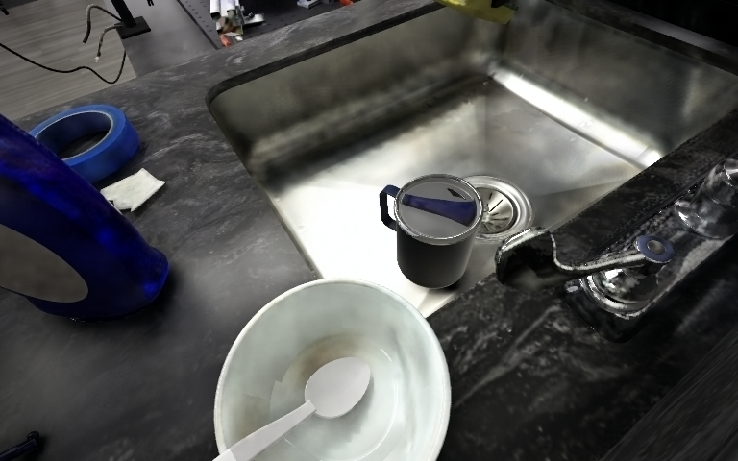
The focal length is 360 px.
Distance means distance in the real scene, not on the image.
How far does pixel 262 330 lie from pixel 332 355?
0.051m

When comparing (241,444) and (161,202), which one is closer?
(241,444)

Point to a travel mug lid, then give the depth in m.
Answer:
[437, 211], 0.365 m

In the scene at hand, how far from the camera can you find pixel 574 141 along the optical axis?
56.3cm

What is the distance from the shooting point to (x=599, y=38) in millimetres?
520

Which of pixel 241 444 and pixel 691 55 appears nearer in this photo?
pixel 241 444

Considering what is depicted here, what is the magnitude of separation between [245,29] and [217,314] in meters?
0.625

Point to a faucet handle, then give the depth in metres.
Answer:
[527,259], 0.162 metres

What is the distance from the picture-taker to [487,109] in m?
0.623

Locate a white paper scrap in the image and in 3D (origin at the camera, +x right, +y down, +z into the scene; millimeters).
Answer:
(141, 184), at (-221, -44, 346)

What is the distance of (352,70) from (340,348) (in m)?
0.476

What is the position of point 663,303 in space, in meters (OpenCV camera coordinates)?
(0.194, 0.048, 0.234)

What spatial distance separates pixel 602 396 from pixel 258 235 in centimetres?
26.8

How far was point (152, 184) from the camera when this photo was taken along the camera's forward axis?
1.128 ft

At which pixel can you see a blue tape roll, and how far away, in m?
(108, 148), 0.350 m

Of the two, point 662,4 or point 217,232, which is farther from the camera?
point 662,4

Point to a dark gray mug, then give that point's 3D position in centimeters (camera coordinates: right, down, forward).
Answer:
(438, 272), at (7.6, 4.6, 38.8)

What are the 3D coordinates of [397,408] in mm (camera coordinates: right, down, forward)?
(17, 105, 209)

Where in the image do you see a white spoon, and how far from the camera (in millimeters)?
(329, 385), 213 millimeters

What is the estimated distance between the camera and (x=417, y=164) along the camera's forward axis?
21.81 inches

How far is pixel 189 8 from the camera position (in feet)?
2.492

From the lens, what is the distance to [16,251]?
0.193 metres

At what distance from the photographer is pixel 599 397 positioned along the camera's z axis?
0.213 metres
